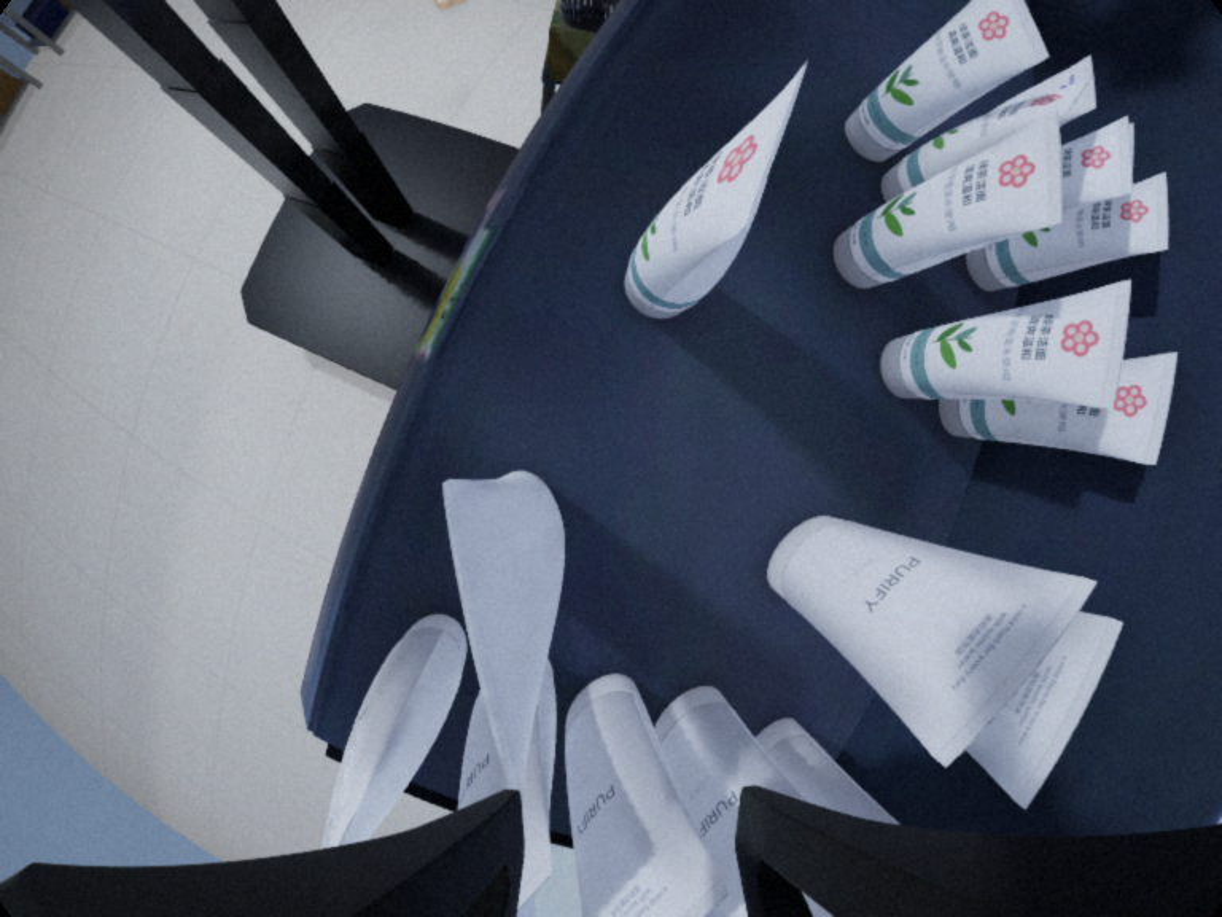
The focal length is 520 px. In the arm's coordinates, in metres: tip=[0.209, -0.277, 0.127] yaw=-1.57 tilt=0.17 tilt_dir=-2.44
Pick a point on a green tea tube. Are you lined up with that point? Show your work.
Green tea tube: pixel (934, 366)
Spot straight below the gripper: (577, 557)
Gap right in the image: about 0.173 m
Gap up in the image: about 0.098 m
Image right, in the arm's axes = (cos(yaw), sin(yaw)) = (cos(-1.57), sin(-1.57)) = (0.001, -1.000)
Image up, in the arm's axes = (-sin(yaw), cos(yaw)) = (1.000, 0.001)
Move = gap right * image right + gap up * image up = 0.173 * (0.001, -1.000) + 0.098 * (1.000, 0.001) = (0.098, -0.173) m
Target = tip + move = (0.209, -0.277) + (0.098, -0.173) = (0.307, -0.450) m
Distance to move = sqrt(0.098^2 + (-0.173)^2) = 0.199 m
Lined up (within 0.02 m)? 0.199 >= 0.02, so no
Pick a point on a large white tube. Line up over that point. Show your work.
Large white tube: pixel (500, 567)
Spot straight below the gripper: (577, 557)
Gap right in the image: about -0.024 m
Gap up in the image: about 0.035 m
Image right, in the arm's axes = (cos(yaw), sin(yaw)) = (cos(-1.57), sin(-1.57)) = (0.001, -1.000)
Image up, in the arm's axes = (-sin(yaw), cos(yaw)) = (1.000, 0.001)
Move = gap right * image right + gap up * image up = -0.024 * (0.001, -1.000) + 0.035 * (1.000, 0.001) = (0.035, 0.024) m
Target = tip + move = (0.209, -0.277) + (0.035, 0.024) = (0.244, -0.253) m
Distance to move = sqrt(0.035^2 + 0.024^2) = 0.042 m
Already lined up (within 0.02 m)? 0.042 >= 0.02, so no
